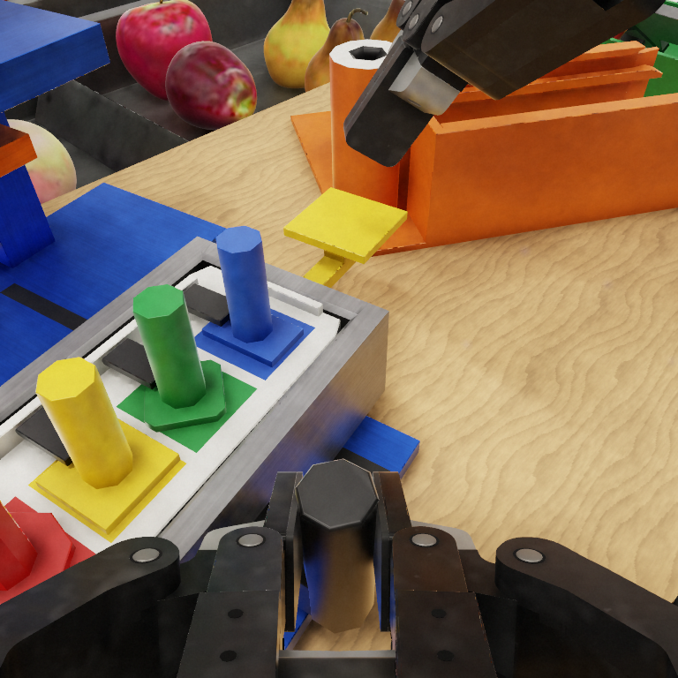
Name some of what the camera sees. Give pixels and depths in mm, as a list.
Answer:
- yellow cylinder [89, 425]: 150 mm
- blue peg [259, 330]: 202 mm
- dark red apple [217, 88]: 559 mm
- green peg [161, 314]: 162 mm

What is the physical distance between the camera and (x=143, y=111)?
650 millimetres

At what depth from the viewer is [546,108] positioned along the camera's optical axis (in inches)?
14.43

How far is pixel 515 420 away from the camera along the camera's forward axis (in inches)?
9.64

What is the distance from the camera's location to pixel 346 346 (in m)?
0.205

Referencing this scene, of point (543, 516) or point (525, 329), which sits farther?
point (525, 329)

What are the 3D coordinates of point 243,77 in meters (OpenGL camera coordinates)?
(-0.086, 0.234, -0.567)

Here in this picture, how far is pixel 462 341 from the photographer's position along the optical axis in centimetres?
27.6

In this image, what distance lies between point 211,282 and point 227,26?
24.70 inches

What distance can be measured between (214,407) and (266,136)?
10.82 inches

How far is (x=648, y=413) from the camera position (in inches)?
9.70

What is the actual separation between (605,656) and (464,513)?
120mm

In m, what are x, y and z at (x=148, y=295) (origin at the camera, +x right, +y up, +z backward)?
(-0.050, 0.012, -0.167)

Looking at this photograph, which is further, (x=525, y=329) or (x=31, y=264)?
(x=31, y=264)

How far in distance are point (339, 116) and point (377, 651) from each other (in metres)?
0.254

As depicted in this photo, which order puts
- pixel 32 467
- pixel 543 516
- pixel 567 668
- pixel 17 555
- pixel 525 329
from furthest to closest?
1. pixel 525 329
2. pixel 543 516
3. pixel 32 467
4. pixel 17 555
5. pixel 567 668

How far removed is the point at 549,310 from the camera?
290 millimetres

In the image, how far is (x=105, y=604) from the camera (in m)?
0.103
